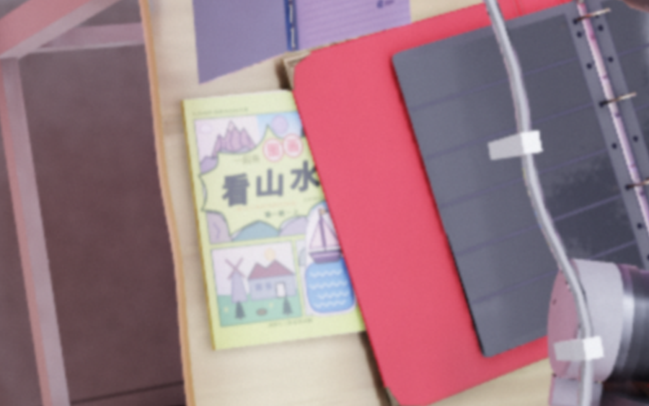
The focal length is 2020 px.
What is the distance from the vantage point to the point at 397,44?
177.4 cm

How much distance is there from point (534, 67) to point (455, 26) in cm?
8.4

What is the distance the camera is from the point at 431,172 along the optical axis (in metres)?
1.766

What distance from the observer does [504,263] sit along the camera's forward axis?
1.789 metres

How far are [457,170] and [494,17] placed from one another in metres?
0.616

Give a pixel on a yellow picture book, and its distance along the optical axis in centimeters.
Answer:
(281,268), 170.1 centimeters

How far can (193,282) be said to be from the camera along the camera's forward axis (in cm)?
167.1

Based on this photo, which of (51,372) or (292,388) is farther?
(51,372)

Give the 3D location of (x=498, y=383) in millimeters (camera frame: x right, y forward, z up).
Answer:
(153, 1789, -159)

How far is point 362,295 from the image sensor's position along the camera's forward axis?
1.725 meters

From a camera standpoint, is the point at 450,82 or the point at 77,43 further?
the point at 77,43

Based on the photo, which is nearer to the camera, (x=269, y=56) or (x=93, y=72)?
(x=269, y=56)

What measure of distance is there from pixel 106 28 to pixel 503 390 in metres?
0.721

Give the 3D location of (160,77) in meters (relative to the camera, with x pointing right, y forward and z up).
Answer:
(-0.136, 1.680, 0.104)

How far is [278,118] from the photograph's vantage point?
1.715 metres

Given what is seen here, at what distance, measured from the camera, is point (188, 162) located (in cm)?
168.0

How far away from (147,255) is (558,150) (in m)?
0.760

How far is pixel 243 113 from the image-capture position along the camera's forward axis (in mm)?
1702
